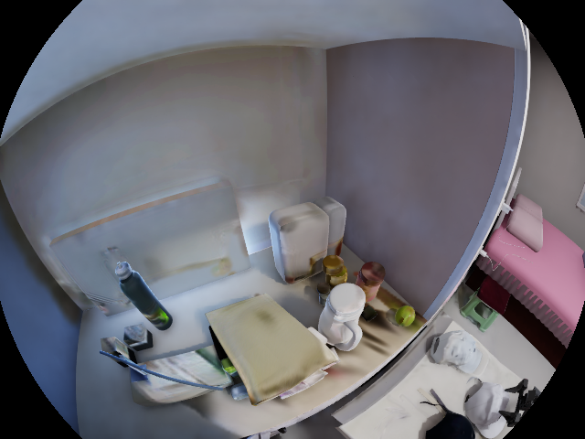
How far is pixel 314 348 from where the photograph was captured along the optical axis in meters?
0.313

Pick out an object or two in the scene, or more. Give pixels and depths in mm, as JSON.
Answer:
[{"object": "pale grey board", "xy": [179, 230], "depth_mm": 387}, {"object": "dark red cushion", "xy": [494, 295], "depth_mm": 931}, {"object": "beige slab", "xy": [256, 343], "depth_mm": 300}, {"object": "dark bottle", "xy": [140, 295], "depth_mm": 302}, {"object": "small dark box", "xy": [134, 335], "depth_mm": 302}, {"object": "pale blue cap", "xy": [460, 350], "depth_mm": 499}]

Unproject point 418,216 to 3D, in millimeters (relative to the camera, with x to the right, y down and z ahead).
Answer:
(232, -6, 338)

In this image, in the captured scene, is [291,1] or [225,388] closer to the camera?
[291,1]

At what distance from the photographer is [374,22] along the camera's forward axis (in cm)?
17.7

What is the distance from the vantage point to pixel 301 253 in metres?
0.420

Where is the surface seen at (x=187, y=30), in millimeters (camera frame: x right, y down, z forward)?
(-135, -244, 167)

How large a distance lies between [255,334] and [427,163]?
1.335 feet

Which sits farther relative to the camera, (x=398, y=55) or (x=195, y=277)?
(x=195, y=277)

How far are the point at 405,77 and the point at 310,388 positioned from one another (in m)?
0.556

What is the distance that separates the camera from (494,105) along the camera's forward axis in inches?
5.89

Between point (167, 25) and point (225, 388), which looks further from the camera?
point (225, 388)

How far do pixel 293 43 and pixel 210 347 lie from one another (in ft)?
2.034

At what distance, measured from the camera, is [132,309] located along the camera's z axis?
15.92 inches

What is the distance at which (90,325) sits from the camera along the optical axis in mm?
334

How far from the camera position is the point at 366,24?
18.9 centimetres

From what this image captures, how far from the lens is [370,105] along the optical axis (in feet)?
1.145

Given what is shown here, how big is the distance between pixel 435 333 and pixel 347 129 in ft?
2.997
